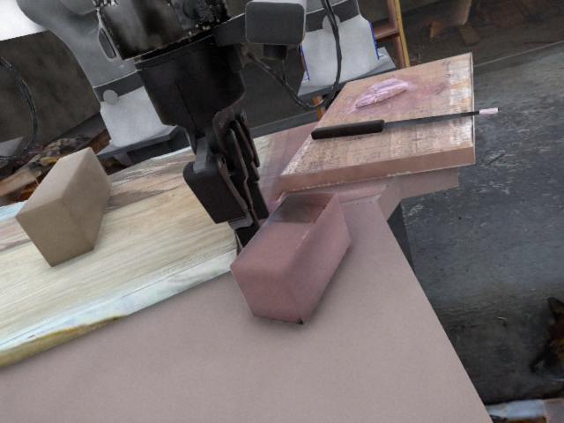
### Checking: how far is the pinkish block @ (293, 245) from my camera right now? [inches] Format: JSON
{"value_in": 11}

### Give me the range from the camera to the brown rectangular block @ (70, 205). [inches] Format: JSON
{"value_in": 17}

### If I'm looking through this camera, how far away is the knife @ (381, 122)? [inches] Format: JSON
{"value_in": 19}

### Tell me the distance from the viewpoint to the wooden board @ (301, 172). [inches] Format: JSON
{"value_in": 18}

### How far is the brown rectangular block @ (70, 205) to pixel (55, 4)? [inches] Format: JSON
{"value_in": 24}

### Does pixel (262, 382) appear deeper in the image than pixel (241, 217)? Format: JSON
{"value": false}

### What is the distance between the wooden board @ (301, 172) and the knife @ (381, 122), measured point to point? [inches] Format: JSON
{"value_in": 4}

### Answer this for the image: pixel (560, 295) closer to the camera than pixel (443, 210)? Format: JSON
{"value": true}

